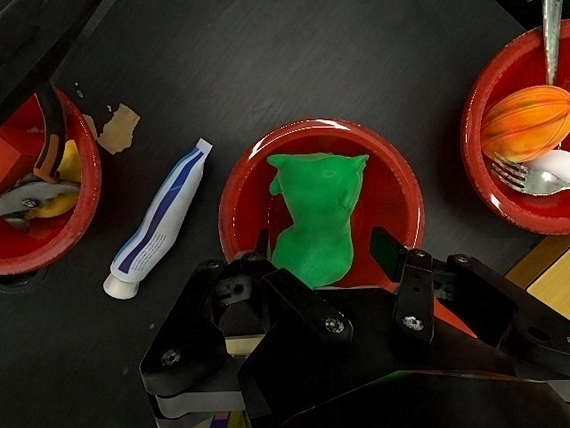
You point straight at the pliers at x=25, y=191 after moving 25.1 centimetres to the left and 2.4 centimetres up.
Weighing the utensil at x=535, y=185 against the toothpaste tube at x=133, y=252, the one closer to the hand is the toothpaste tube.
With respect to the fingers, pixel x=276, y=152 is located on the left.
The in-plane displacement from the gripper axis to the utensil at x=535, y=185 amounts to 20.3 centimetres to the right and 2.7 centimetres up.
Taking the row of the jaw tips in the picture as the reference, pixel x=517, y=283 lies below it.
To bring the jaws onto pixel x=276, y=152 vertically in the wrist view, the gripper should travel 5.6 centimetres up.
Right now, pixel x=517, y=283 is 22.7 centimetres from the gripper tips.
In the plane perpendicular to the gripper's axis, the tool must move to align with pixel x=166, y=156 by 14.7 centimetres to the left and 4.8 centimetres up.
